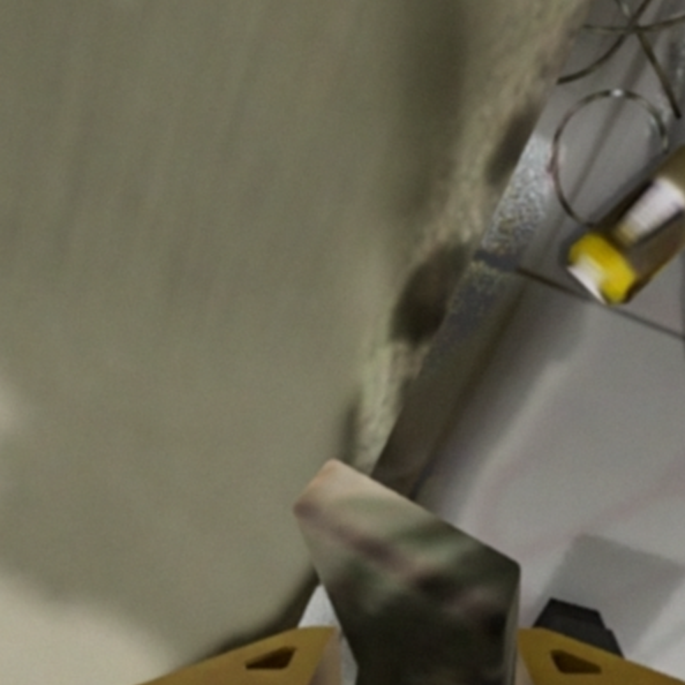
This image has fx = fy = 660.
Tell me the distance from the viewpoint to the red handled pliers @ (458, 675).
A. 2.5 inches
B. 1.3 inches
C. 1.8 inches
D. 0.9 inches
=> A. 2.5 inches
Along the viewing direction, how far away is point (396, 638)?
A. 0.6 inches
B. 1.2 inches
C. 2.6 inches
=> C. 2.6 inches
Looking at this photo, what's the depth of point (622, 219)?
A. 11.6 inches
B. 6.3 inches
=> A. 11.6 inches
